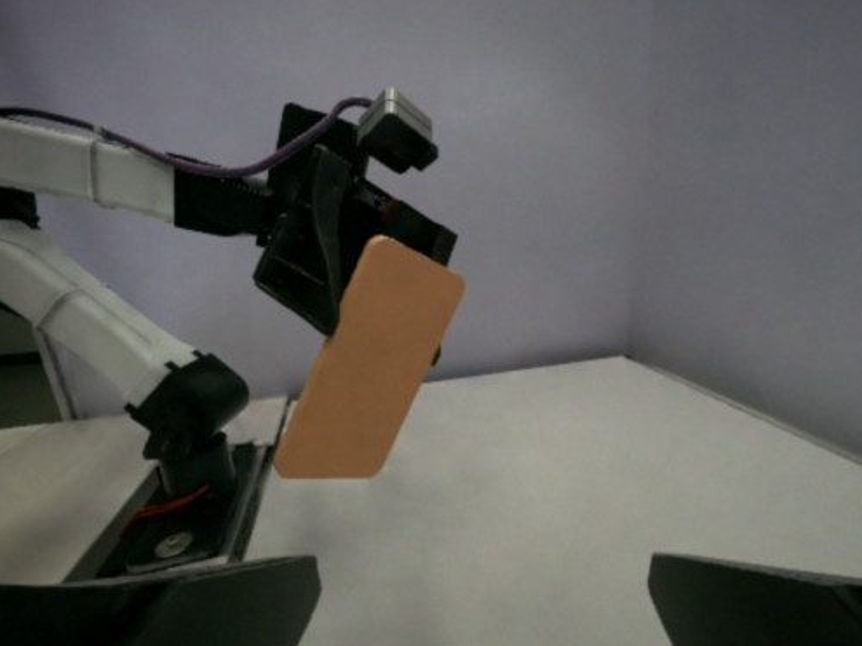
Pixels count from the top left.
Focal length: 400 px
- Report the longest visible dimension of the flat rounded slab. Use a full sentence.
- The longest visible dimension of the flat rounded slab is 0.159 m.
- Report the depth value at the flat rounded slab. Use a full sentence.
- In this image, the depth of the flat rounded slab is roughly 0.260 m.
